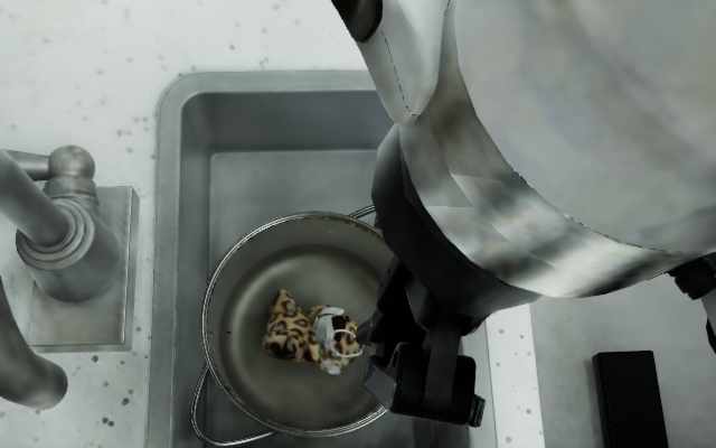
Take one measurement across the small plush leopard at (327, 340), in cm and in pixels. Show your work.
Physical span ≈ 6.1 cm
Opposite edges: (268, 320), (362, 352)
Span in pixels = sqrt((362 - 268)^2 + (352 - 320)^2) = 99 px
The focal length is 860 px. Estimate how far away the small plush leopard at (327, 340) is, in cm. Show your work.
Depth = focal length * physical span / span in pixels = 860 * 6.1 / 99 = 53.0 cm
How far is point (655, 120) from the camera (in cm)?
13.4
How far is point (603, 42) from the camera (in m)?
0.129
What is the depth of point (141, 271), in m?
0.488
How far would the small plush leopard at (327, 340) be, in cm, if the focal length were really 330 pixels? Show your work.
Depth = focal length * physical span / span in pixels = 330 * 6.1 / 99 = 20.3 cm
